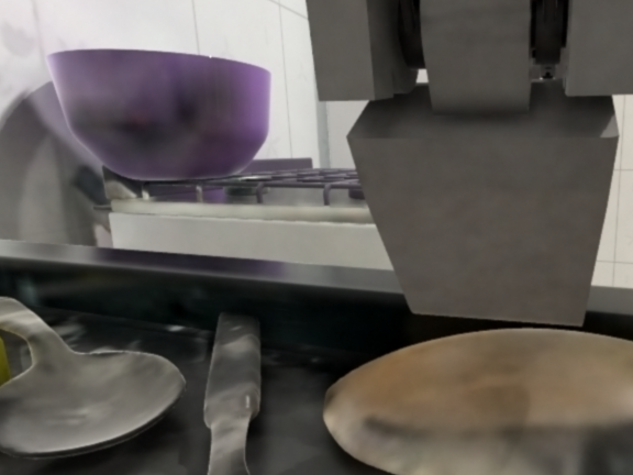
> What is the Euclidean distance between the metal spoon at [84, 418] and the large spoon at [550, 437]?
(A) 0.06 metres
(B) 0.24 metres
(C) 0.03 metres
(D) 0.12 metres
(D) 0.12 metres
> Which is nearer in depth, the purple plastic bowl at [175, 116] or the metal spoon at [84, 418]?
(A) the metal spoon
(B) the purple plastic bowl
(A) the metal spoon
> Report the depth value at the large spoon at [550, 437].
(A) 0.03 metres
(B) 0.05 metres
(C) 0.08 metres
(C) 0.08 metres
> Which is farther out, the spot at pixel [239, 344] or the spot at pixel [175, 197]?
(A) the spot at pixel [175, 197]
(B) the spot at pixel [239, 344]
(A) the spot at pixel [175, 197]
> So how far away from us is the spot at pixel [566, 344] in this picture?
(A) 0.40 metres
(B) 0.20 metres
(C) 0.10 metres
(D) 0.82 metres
(C) 0.10 metres
